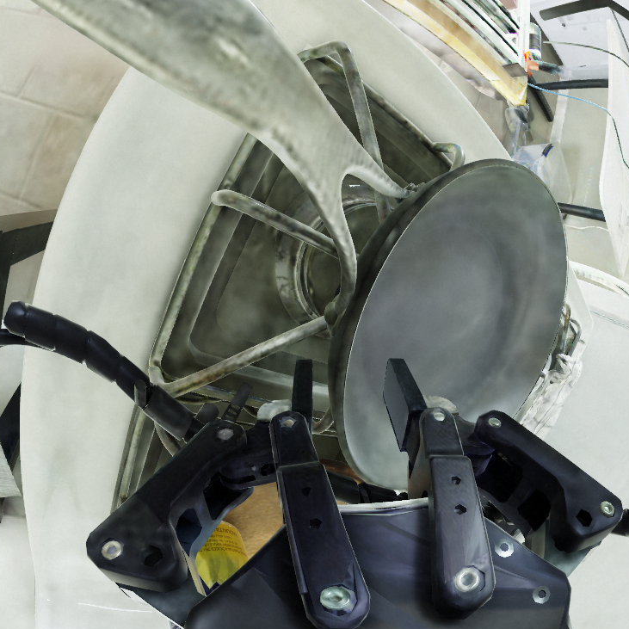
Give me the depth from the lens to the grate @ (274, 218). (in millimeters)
Roughly 134 mm from the viewpoint.
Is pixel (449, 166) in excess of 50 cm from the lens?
No.
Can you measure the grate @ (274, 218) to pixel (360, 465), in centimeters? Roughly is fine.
13 cm
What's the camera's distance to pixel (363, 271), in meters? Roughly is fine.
That's 0.12 m.
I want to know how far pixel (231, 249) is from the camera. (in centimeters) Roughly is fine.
I'd estimate 18 cm.
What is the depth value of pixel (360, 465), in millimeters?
154 mm.
